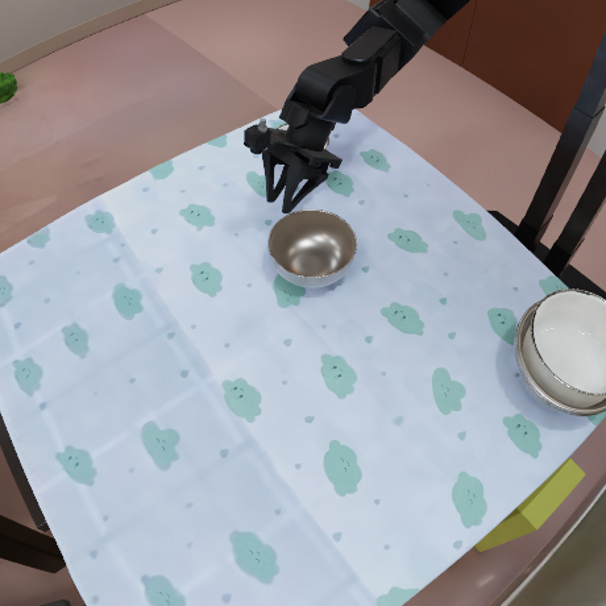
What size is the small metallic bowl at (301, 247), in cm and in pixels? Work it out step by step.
Physical span ≈ 13.0 cm
Edge pixels: (268, 248), (357, 248)
Span in the image = 357 - 268 = 89 px
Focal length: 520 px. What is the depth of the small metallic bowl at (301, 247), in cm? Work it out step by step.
Distance from the camera = focal length × physical span / span in the image = 520 × 13.0 / 89 = 76.0 cm
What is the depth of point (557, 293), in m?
0.666
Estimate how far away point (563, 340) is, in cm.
70.3
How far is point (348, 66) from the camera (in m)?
0.650
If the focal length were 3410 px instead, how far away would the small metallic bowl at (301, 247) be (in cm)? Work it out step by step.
Distance from the camera = focal length × physical span / span in the image = 3410 × 13.0 / 89 = 498.1 cm
